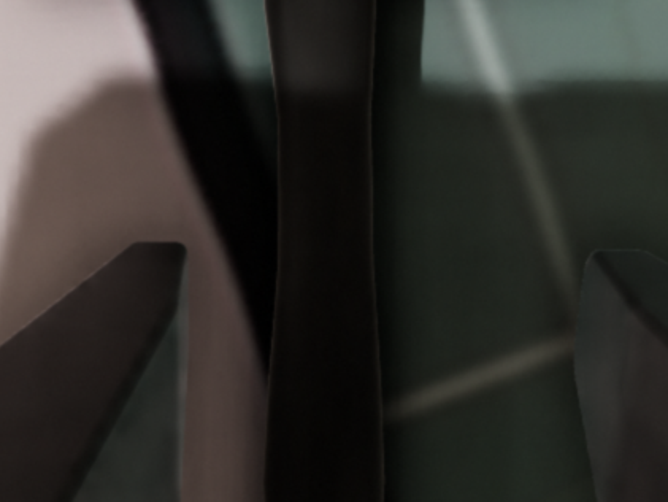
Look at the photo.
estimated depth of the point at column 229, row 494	0.135 meters.
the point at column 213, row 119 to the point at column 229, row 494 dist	0.034 meters.
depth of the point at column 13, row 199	0.132 meters.
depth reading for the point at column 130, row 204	0.133 meters.
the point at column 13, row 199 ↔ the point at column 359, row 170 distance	0.032 meters.
